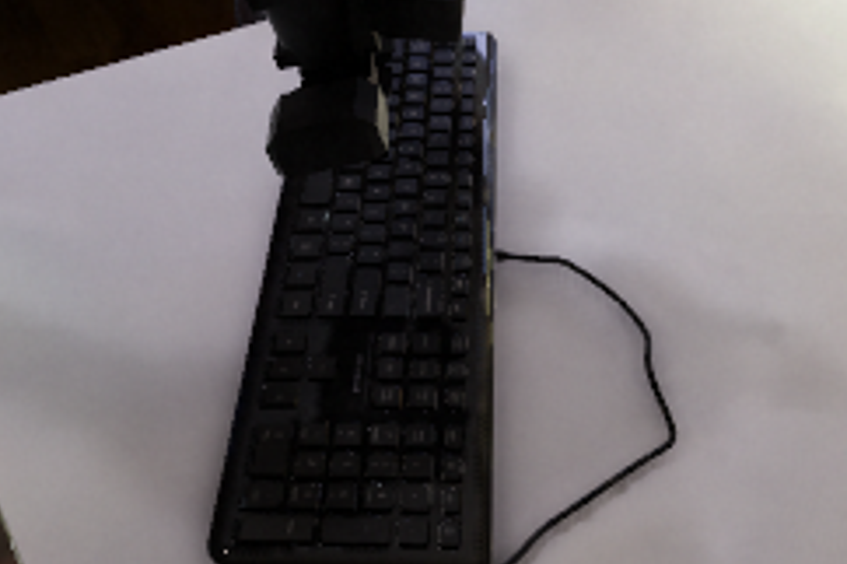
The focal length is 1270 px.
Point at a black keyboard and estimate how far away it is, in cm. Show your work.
Location: (348, 282)
Endpoints: (259, 300), (493, 310)
Apparent span = sqrt((493 - 259)^2 + (310 - 300)^2) = 234 px
Physical span: about 13.9 cm
Depth = focal length * physical span / apparent span = 1270 * 13.9 / 234 = 75.4 cm
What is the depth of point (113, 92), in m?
0.908
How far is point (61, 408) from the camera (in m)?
0.695
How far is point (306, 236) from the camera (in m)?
0.786
